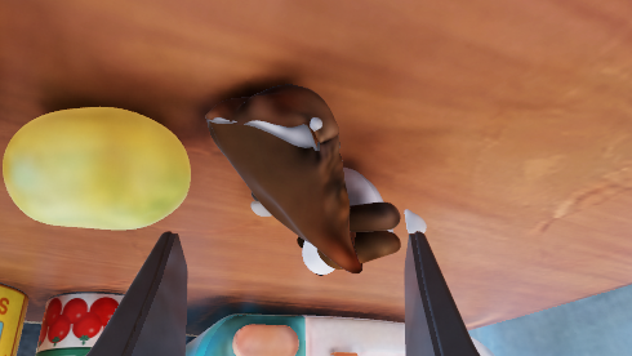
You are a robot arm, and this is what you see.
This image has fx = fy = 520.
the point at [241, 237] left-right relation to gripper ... left
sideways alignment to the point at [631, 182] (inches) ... right: 4.5
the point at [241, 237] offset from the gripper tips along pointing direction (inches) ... 3.3
